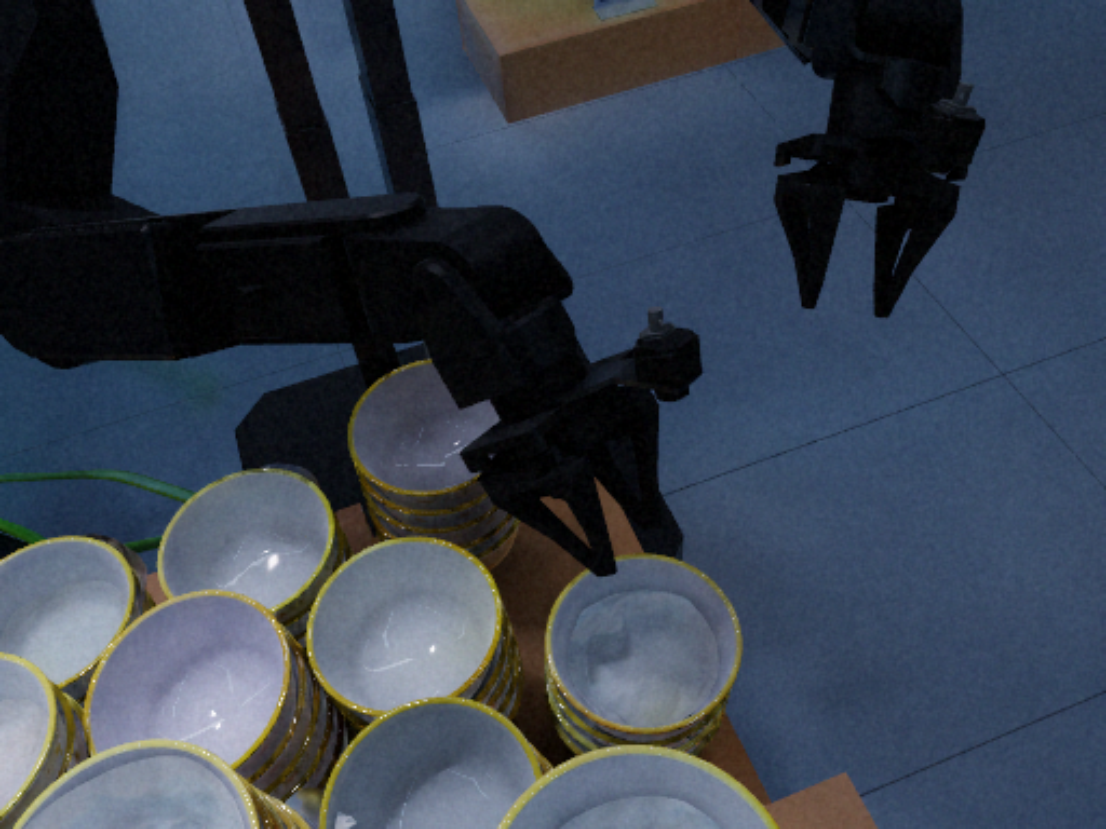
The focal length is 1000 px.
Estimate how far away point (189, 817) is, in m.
0.474
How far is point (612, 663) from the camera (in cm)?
65.8
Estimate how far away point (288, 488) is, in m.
0.714
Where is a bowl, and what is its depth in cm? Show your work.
Pixel: (394, 642)
Opposite edges: (306, 645), (500, 604)
Size in pixels = √((500 - 306)² + (645 - 604)²) = 198 px
Actual size ≈ 11.9 cm
Distance from the camera = focal length × actual size / size in pixels = 1000 × 11.9 / 198 = 60.1 cm
